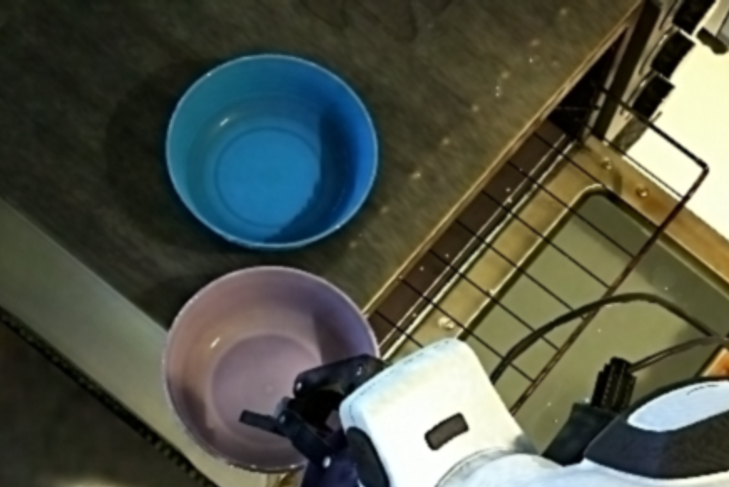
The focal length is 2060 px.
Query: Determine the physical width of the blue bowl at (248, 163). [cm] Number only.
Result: 11.5
